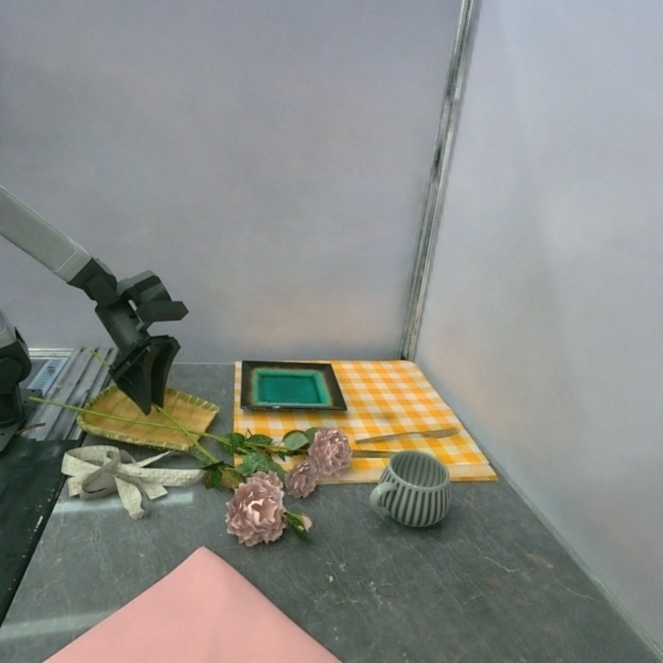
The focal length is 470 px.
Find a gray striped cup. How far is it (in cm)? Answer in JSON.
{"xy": [416, 482], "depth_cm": 74.7}
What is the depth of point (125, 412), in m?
0.85
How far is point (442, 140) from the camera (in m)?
1.04
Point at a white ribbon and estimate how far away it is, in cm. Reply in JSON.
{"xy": [130, 473], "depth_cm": 68.2}
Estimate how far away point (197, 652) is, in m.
0.47
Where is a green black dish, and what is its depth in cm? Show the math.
Pixel: (263, 385)
Edges: (240, 384), (339, 387)
Span in pixels = √((339 − 240)² + (387 − 384)²) = 99 px
Actual span ≈ 20.7 cm
Depth = focal length × actual span ÷ span in pixels = 470 × 20.7 ÷ 99 = 98.3 cm
